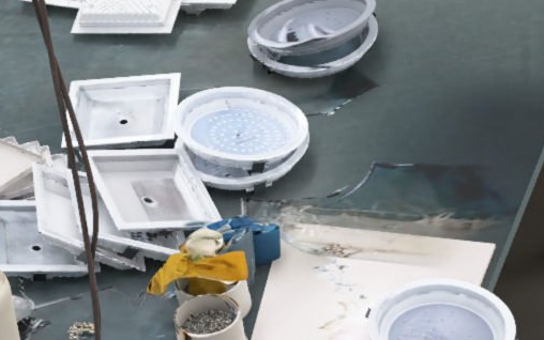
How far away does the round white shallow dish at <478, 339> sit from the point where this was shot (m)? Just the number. 3.88
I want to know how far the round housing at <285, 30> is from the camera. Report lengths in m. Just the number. 4.39
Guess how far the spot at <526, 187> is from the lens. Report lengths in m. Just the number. 4.11
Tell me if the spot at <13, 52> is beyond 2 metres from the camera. yes
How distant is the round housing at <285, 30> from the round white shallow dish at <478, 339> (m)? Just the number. 0.68
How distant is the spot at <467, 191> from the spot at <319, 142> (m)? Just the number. 0.23
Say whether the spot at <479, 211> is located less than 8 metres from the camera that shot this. yes
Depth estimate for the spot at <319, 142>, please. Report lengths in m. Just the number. 4.24
